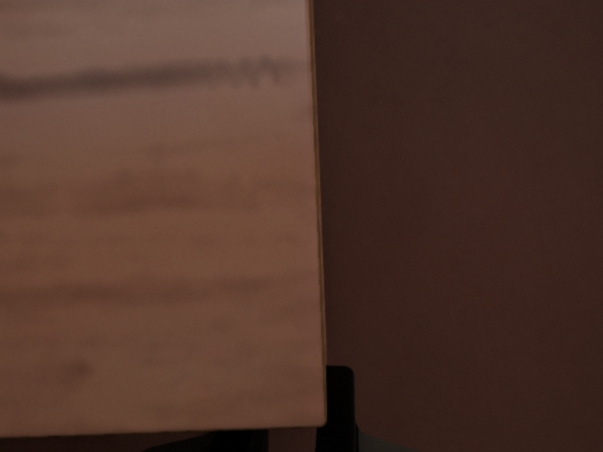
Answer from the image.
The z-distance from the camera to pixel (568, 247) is 325 mm.
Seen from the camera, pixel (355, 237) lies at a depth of 328 mm.
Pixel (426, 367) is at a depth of 323 mm.
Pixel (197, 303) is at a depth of 117 mm.
